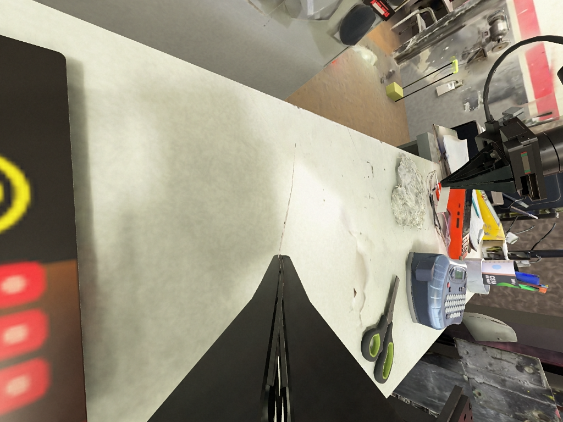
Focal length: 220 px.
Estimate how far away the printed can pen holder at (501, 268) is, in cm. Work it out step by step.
Real size ≈ 6.0 cm
Edge pixels: (501, 260), (501, 285)
Size in the image = 285 - 260 = 25 px
Distance = focal length * real size / size in the image = 220 * 6.0 / 25 = 52.8 cm
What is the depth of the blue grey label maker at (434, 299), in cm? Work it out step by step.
Real size ≈ 11.7 cm
Edge pixels: (433, 329), (437, 253)
Size in the image = sqrt((437 - 433)^2 + (329 - 253)^2) = 76 px
Distance = focal length * real size / size in the image = 220 * 11.7 / 76 = 33.9 cm
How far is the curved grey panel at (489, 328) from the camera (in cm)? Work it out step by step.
Real size ≈ 6.1 cm
Edge pixels: (488, 341), (490, 317)
Size in the image = sqrt((490 - 488)^2 + (341 - 317)^2) = 24 px
Distance = focal length * real size / size in the image = 220 * 6.1 / 24 = 55.9 cm
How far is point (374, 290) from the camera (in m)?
0.31
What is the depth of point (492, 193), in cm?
94.5
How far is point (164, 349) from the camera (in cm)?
14.3
